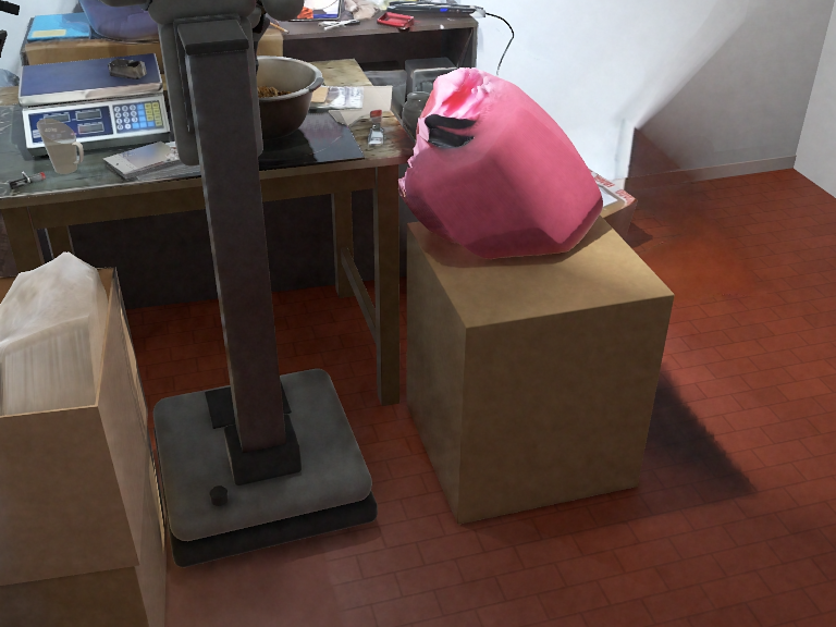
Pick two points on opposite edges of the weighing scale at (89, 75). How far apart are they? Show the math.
Actual size ≈ 32.9 cm
Opposite edges: (18, 86), (159, 72)
Size in pixels = √((159 − 18)² + (86 − 72)²) = 142 px
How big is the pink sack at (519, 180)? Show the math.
Actual size ≈ 48.8 cm
Opposite edges: (416, 131), (597, 218)
Size in pixels = √((597 − 416)² + (218 − 131)²) = 201 px
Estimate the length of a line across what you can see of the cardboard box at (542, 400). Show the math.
Actual size ≈ 64.4 cm
Opposite edges: (537, 254), (546, 506)
Size in pixels = √((546 − 537)² + (506 − 254)²) = 252 px
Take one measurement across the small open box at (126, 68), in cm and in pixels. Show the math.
Actual size ≈ 9.0 cm
Opposite edges: (107, 66), (145, 71)
Size in pixels = √((145 − 107)² + (71 − 66)²) = 38 px
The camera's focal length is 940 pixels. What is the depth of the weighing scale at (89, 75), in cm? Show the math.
Depth = focal length × actual size ÷ size in pixels = 940 × 32.9 ÷ 142 = 217.8 cm
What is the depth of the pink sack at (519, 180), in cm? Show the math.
Depth = focal length × actual size ÷ size in pixels = 940 × 48.8 ÷ 201 = 228.2 cm
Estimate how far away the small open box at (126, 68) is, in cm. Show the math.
Depth = focal length × actual size ÷ size in pixels = 940 × 9.0 ÷ 38 = 222.6 cm
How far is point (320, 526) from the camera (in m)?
2.216
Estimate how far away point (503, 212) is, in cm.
212.0
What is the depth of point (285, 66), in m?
2.369
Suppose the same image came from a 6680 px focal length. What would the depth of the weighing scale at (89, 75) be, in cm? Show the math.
Depth = focal length × actual size ÷ size in pixels = 6680 × 32.9 ÷ 142 = 1547.7 cm
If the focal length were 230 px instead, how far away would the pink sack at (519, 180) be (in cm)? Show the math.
Depth = focal length × actual size ÷ size in pixels = 230 × 48.8 ÷ 201 = 55.8 cm
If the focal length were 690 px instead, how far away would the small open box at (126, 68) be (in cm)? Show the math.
Depth = focal length × actual size ÷ size in pixels = 690 × 9.0 ÷ 38 = 163.4 cm
